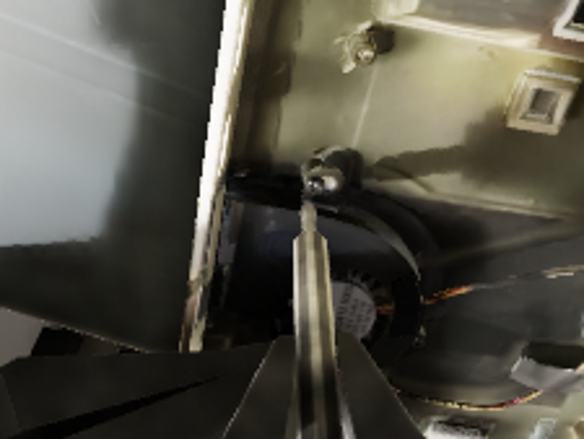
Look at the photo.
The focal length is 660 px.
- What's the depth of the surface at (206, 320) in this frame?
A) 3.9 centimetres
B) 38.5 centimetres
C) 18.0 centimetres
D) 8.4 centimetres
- C
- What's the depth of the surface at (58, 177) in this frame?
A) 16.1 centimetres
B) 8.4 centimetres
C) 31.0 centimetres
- A
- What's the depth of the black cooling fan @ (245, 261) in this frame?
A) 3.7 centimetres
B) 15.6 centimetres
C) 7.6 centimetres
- B
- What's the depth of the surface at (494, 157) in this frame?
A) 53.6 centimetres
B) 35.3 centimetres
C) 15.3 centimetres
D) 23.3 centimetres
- C
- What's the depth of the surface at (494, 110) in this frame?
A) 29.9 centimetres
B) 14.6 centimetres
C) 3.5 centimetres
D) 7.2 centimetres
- B
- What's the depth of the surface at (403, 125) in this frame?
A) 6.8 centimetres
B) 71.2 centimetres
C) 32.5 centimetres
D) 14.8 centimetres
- D
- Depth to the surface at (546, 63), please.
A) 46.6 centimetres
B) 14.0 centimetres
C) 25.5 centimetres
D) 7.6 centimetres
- B
